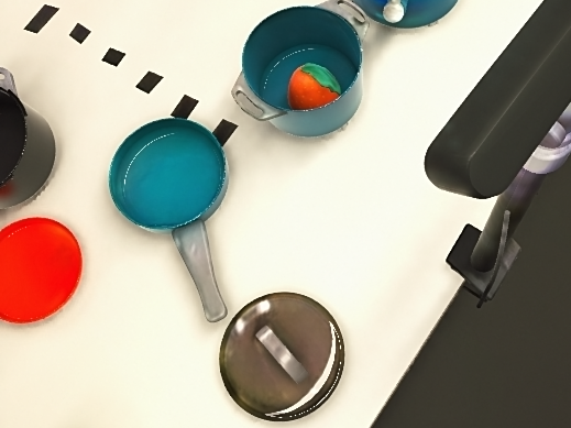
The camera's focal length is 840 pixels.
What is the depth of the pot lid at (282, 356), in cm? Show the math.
Physical size ≈ 11.2 cm
Opposite edges: (282, 291), (282, 421)
Size in the image = 421 − 291 = 130 px
Distance = focal length × physical size / size in the image = 840 × 11.2 / 130 = 72.4 cm
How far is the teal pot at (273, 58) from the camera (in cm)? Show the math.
Physical size ≈ 13.0 cm
Opposite edges: (286, 132), (322, 2)
Size in the image = √((322 − 286)² + (132 − 2)²) = 135 px
Distance = focal length × physical size / size in the image = 840 × 13.0 / 135 = 80.9 cm
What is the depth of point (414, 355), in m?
0.750
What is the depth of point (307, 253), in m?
0.791
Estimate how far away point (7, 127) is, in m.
0.845
